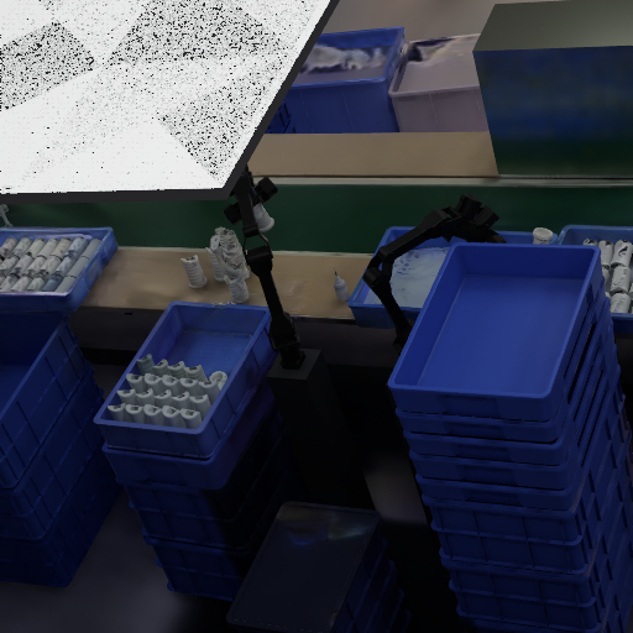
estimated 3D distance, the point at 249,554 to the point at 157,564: 41 centimeters
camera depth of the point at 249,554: 496 centimeters
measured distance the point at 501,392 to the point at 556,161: 157 centimeters
